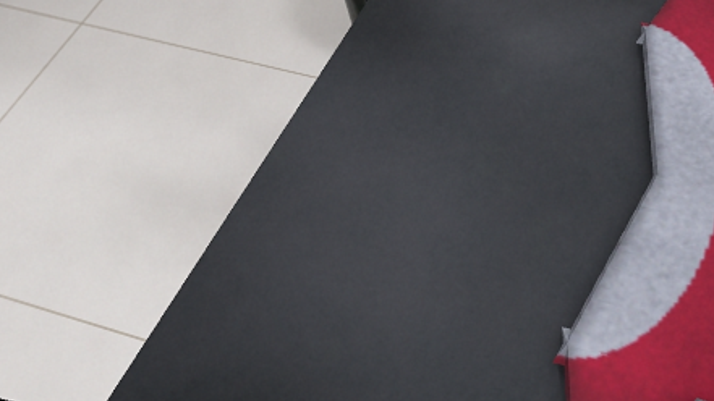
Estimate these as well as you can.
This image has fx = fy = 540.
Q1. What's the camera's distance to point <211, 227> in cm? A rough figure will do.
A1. roughly 116 centimetres

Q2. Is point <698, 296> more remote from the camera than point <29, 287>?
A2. no

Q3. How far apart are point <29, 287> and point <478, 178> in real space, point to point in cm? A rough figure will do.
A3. roughly 118 centimetres

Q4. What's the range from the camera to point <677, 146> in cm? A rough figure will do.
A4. roughly 17 centimetres

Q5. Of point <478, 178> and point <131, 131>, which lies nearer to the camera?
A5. point <478, 178>

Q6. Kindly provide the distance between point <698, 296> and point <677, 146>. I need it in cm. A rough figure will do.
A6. roughly 6 centimetres

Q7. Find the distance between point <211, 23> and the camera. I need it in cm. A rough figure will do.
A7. roughly 143 centimetres

